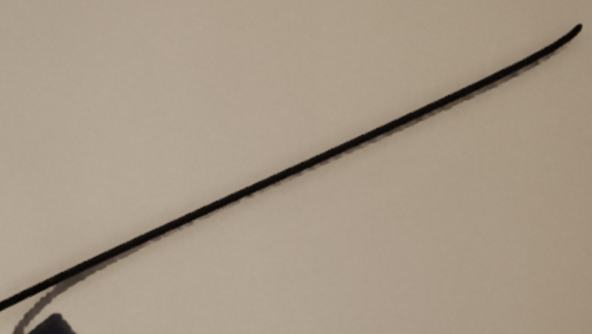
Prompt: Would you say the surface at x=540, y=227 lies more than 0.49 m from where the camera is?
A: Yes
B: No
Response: A

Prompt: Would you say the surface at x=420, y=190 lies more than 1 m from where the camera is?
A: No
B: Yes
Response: A

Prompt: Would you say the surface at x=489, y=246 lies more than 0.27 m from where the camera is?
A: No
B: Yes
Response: B

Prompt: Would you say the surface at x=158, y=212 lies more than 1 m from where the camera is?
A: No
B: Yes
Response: A

